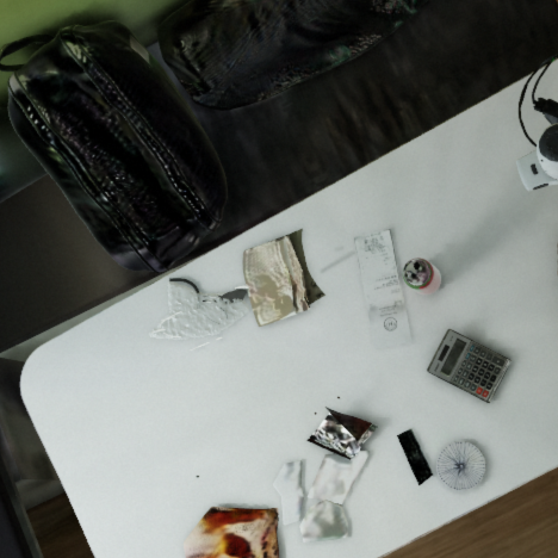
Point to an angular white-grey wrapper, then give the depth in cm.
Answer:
(289, 489), 340.3 cm

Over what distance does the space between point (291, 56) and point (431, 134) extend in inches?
18.13

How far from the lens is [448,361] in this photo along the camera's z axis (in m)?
3.333

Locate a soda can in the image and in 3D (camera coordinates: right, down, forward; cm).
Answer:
[414,276], at (27.6, -0.6, 327.2)

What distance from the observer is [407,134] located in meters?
3.659

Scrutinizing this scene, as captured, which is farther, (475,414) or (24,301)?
(24,301)

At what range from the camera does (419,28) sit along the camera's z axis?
3684 millimetres

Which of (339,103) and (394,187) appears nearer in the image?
(394,187)

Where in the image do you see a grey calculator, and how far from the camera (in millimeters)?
[482,374], 3317 millimeters

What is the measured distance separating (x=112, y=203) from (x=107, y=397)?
1.403 feet

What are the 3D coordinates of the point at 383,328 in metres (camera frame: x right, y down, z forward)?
(0.221, 0.105, 3.397)

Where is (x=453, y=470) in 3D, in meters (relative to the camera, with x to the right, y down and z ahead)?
(0.362, 0.397, 3.315)

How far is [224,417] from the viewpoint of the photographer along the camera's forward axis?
3.464 m

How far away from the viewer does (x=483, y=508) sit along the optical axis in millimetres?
4026

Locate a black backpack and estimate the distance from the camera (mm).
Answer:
(101, 152), 3493 mm

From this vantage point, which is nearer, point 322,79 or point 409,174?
point 409,174

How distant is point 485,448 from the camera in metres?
3.312

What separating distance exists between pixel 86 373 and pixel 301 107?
79.2 centimetres

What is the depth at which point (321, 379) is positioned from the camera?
342.0 cm

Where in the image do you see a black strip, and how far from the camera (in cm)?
(415, 448), 334.5 cm

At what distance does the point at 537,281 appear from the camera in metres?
3.329

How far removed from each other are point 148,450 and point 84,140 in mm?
687
